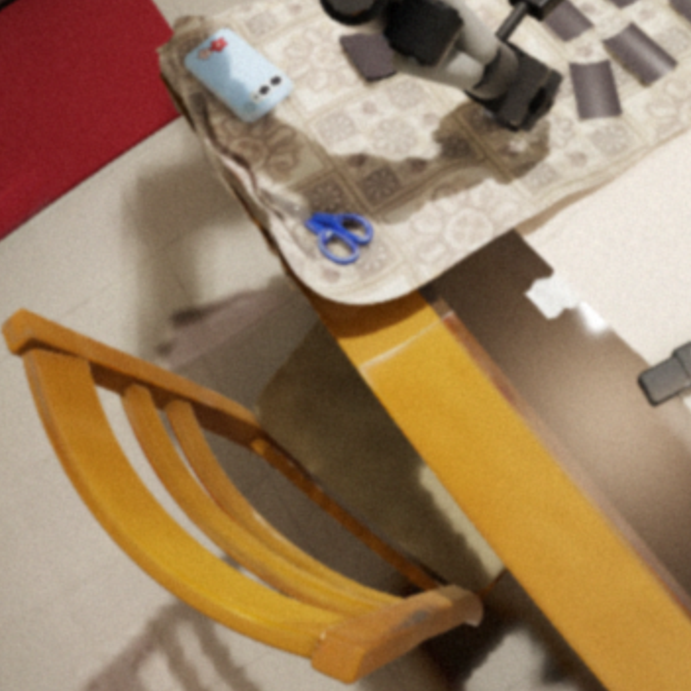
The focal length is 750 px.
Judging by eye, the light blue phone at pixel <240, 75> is 833 millimeters from the camera.
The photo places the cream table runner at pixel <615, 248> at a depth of 699 millimeters.
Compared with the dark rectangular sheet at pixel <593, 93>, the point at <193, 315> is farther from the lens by 873 millimeters.
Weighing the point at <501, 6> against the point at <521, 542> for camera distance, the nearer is the point at <521, 542>.
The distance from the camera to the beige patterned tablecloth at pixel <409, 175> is 750 millimeters.
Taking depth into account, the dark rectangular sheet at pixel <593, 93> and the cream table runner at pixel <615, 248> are 191 millimeters apart.
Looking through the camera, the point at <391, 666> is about 1302 millimeters away.
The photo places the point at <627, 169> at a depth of 723 millimeters.
